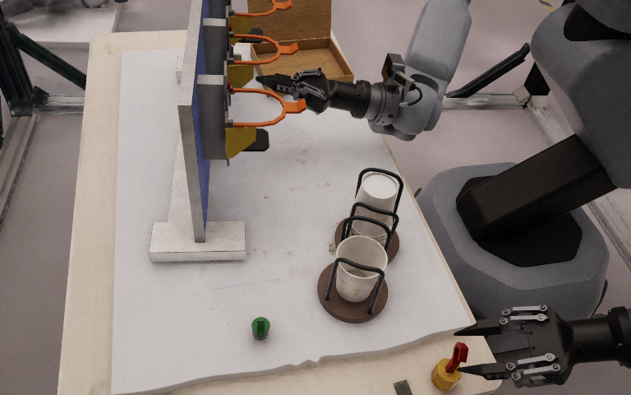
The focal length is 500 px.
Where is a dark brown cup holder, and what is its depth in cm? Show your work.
Pixel: (352, 312)
Edge pixels: (318, 282), (386, 302)
Apparent size = sqrt((386 - 318)^2 + (302 - 282)^2) = 71 px
True size ≈ 10.6 cm
Distance from the camera = focal length * true size / apparent size = 500 * 10.6 / 71 = 74.6 cm
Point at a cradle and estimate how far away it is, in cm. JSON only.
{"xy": [259, 139], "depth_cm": 75.8}
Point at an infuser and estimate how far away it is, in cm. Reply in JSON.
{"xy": [260, 323], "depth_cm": 64.8}
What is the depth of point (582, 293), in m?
1.259
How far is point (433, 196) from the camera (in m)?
1.404
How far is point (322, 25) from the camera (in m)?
1.181
